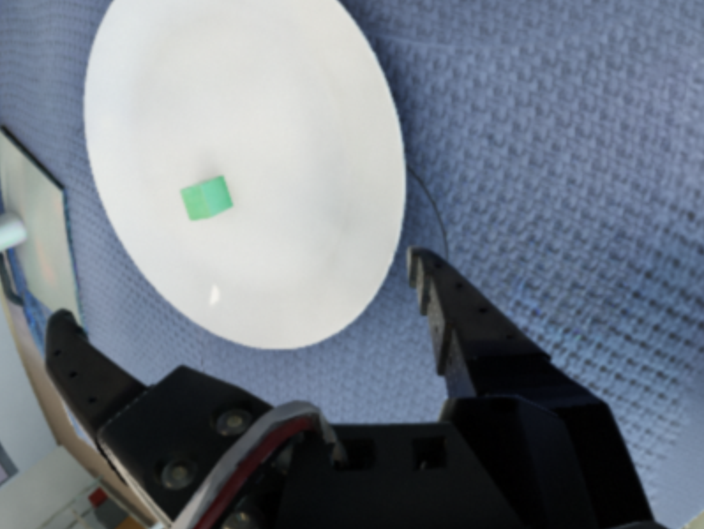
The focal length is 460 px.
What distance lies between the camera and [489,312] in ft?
0.31

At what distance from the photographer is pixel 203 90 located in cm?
23.9

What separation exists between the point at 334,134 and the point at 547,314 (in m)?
0.14

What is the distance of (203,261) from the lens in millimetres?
304

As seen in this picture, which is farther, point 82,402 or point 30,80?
point 30,80

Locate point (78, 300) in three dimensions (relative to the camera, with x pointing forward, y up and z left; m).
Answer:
(0.442, -0.043, 0.302)

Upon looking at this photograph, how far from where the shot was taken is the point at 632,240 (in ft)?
0.56

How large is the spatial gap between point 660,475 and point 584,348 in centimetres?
10.9

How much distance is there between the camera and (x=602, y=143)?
0.16 meters

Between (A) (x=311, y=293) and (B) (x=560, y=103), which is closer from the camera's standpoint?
(B) (x=560, y=103)

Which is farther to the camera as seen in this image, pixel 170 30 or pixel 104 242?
pixel 104 242

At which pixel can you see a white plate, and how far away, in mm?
(166, 85), 251 mm

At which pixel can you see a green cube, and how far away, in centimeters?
[202,198], 24.6 centimeters

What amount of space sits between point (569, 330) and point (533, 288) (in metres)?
0.03

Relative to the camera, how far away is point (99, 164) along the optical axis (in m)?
0.30

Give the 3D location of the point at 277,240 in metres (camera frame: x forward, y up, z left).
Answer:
(0.262, 0.014, 0.043)

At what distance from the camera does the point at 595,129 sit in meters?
0.16

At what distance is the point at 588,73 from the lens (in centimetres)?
15.2

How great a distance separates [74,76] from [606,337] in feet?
1.31
